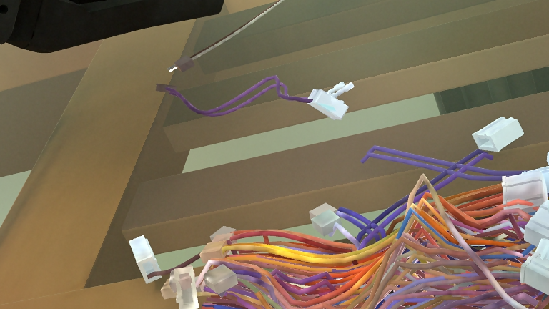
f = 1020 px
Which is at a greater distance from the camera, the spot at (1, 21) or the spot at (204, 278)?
The spot at (1, 21).
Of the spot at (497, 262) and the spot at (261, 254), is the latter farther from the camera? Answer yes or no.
Yes.
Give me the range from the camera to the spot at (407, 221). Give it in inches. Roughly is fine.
Roughly 9 in.
